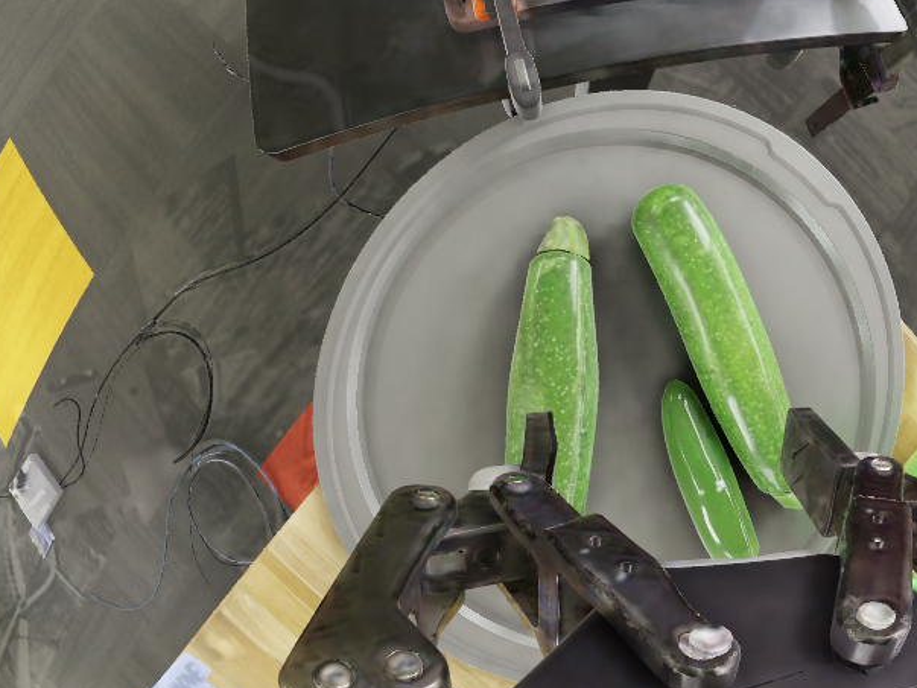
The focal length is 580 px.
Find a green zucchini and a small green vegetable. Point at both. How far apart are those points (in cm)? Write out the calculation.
Green zucchini: at (753, 413), depth: about 27.1 cm
Small green vegetable: at (733, 541), depth: about 28.0 cm
Offset in the image plane: about 7.0 cm
Depth offset = 28.0 - 27.1 = 0.9 cm
Total distance = sqrt(offset in the image plane^2 + depth offset^2) = sqrt(7.0^2 + 0.9^2) = 7.1 cm
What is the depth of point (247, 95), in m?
1.091
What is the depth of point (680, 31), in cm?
31.2
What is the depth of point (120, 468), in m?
1.084
